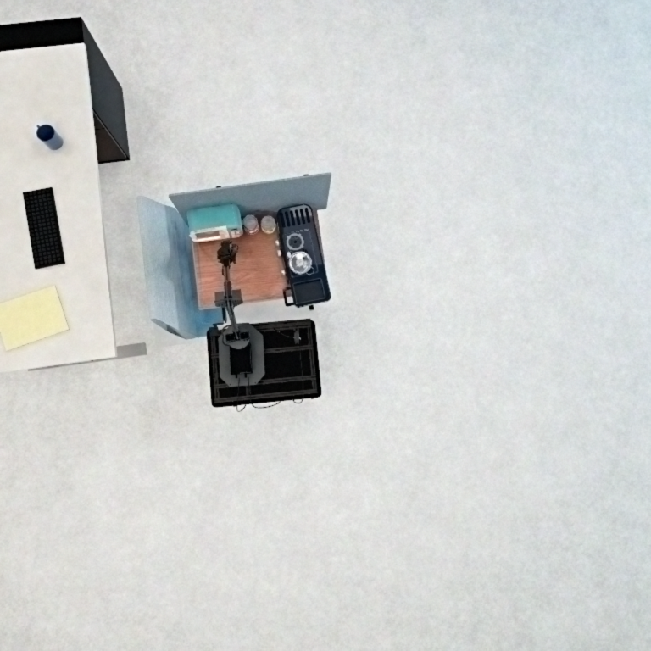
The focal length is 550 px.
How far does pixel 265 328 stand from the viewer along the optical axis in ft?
8.20

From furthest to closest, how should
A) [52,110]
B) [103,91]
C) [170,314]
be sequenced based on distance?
1. [103,91]
2. [52,110]
3. [170,314]

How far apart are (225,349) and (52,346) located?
2.461 ft

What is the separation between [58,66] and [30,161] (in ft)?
1.57

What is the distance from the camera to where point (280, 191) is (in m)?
2.35

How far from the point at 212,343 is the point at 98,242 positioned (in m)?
0.69

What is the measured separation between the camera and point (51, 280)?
2452mm

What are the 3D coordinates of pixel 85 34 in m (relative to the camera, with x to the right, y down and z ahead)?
(-1.192, -1.444, 2.728)

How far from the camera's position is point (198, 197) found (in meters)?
2.26

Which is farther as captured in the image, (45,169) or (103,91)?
(103,91)

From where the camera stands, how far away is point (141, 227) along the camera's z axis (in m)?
2.38

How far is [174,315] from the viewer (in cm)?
238.6

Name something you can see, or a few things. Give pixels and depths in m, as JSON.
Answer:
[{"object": "toy stove", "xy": [303, 225], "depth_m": 2.490}, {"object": "computer keyboard", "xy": [47, 214], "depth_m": 2.476}, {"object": "cylindrical container", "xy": [54, 142], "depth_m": 2.470}]

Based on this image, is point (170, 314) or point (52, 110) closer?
point (170, 314)

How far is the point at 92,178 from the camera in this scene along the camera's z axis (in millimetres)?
2520

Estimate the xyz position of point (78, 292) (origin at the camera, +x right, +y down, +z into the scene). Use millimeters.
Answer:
(-1102, -149, 2452)

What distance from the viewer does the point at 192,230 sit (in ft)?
7.75

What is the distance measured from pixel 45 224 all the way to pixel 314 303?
125.8 cm
